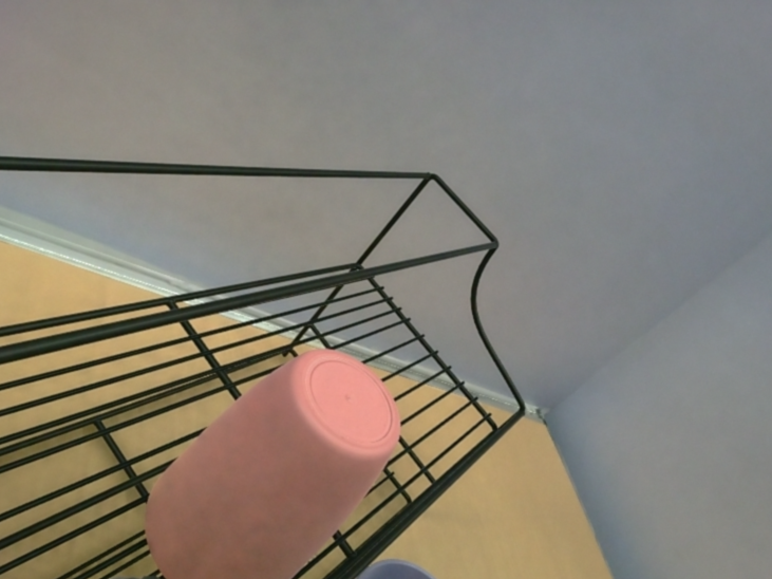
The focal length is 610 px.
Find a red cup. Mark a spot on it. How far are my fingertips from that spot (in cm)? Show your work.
Where the fingertips would meet: at (421, 567), depth: about 9.3 cm
Red cup: at (212, 553), depth: about 24.6 cm
Forward = object depth - fingertip depth = 24.6 - 9.3 = 15.3 cm
Right of the fingertips: about -8.2 cm
Down from the fingertips: about 6.0 cm
Straight-line distance = sqrt(forward^2 + right^2 + down^2) = sqrt(15.3^2 + (-8.2)^2 + 6.0^2) = 18.4 cm
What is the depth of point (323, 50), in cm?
49.5
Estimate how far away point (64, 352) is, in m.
0.47
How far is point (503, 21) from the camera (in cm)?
50.8
